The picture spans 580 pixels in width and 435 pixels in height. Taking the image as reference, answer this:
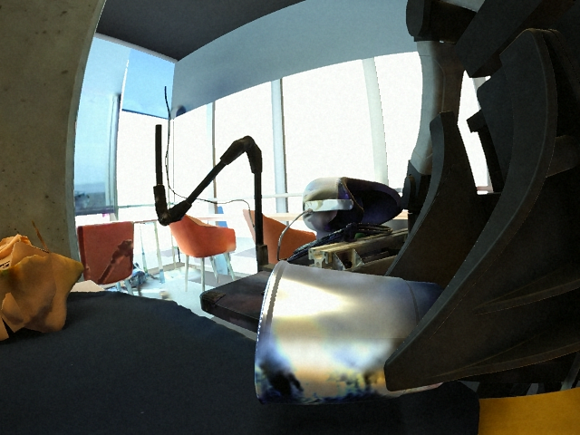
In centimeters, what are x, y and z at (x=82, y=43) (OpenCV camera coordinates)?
(-40.8, -34.4, 30.1)

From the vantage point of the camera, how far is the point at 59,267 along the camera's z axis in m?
0.18

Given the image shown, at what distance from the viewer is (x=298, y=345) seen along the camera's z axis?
0.07 m

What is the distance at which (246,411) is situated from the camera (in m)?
0.12

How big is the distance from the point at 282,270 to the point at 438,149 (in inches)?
4.32

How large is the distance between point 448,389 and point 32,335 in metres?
0.36

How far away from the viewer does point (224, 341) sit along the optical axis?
193mm

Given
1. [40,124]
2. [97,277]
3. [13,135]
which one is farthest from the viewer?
[97,277]

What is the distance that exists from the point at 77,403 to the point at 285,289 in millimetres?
161

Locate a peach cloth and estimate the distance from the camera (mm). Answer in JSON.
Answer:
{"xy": [22, 268], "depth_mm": 138}

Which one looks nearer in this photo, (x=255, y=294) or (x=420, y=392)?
(x=420, y=392)

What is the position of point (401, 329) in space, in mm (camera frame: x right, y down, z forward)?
(37, 37, 73)

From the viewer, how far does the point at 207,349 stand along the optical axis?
181 mm

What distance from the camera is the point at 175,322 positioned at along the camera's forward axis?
228 mm

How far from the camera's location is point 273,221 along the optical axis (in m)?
1.37

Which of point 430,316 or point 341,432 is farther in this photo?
point 341,432

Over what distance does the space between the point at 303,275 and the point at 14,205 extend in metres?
0.47

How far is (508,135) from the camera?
77 millimetres
